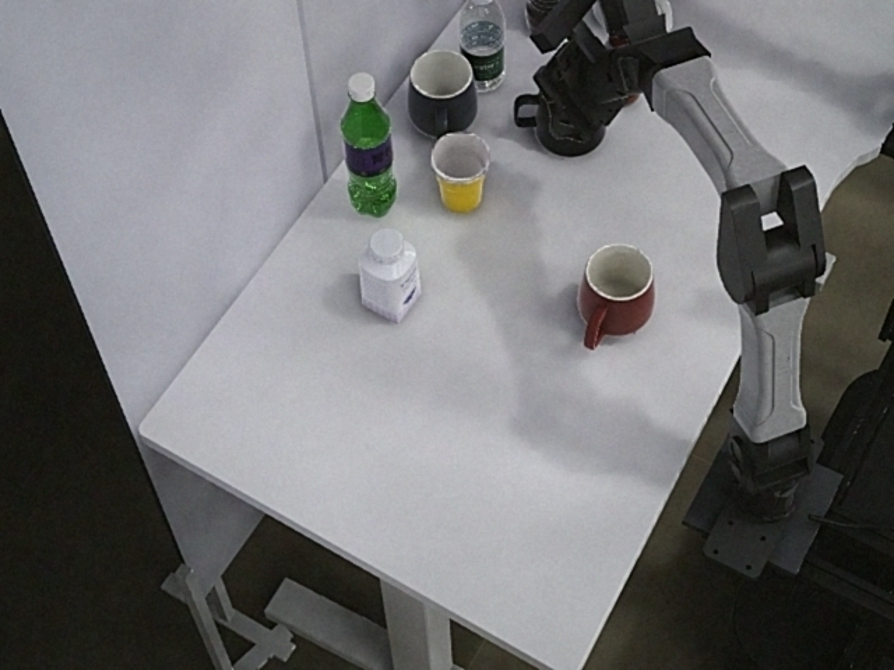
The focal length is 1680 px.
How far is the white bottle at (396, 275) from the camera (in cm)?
205.0
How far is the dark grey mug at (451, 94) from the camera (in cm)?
213.0
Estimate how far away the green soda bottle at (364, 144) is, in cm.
198.9
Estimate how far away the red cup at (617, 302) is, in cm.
200.5
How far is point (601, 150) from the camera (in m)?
2.176
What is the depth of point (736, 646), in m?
2.427
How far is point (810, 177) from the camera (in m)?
1.610
